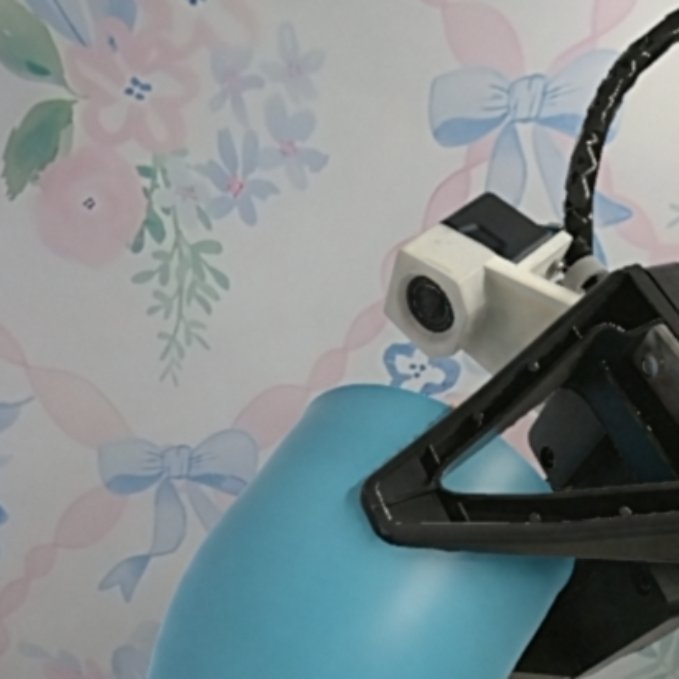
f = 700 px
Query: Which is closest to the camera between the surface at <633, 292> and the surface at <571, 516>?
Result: the surface at <571, 516>
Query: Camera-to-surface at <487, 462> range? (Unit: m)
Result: 0.150 m
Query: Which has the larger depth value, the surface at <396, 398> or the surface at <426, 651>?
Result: the surface at <396, 398>
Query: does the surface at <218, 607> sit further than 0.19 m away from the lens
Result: no
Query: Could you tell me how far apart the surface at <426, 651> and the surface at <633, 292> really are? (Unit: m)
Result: 0.090 m
